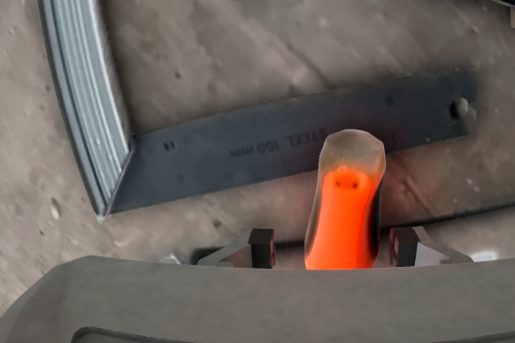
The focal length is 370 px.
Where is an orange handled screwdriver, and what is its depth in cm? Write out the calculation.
Position in the image: (342, 229)
Opposite edges: (314, 198), (381, 203)
Size in the image = sqrt((381 - 314)**2 + (203 - 198)**2) = 67 px
Actual size ~ 2.7 cm
Depth = focal length * actual size / size in the image = 370 * 2.7 / 67 = 14.9 cm
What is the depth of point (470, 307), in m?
0.092
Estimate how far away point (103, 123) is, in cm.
15.3
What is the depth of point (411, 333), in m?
0.084
